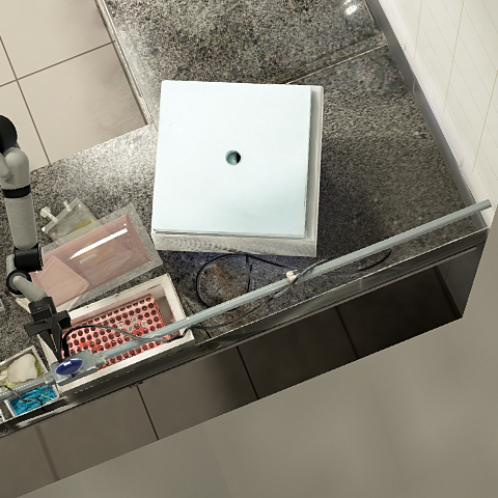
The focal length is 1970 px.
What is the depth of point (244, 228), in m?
4.439
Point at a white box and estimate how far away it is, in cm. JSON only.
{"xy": [5, 363], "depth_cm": 465.9}
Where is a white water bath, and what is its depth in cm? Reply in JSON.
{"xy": [163, 287], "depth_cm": 460.1}
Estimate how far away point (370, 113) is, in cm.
482.5
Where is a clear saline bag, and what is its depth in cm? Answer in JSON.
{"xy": [70, 220], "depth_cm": 478.6}
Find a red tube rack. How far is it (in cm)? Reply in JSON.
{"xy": [147, 310], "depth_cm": 459.2}
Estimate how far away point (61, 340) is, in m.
4.374
